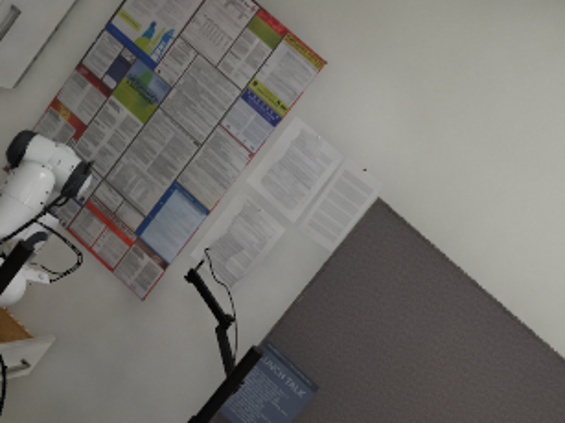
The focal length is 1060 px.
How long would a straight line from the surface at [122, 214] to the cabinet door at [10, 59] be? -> about 0.60 m
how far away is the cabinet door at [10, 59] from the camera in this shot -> about 3.48 m
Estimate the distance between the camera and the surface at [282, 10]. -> about 3.30 m
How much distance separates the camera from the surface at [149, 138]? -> about 3.45 m
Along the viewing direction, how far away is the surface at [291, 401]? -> about 3.25 m
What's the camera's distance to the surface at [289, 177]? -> about 3.28 m
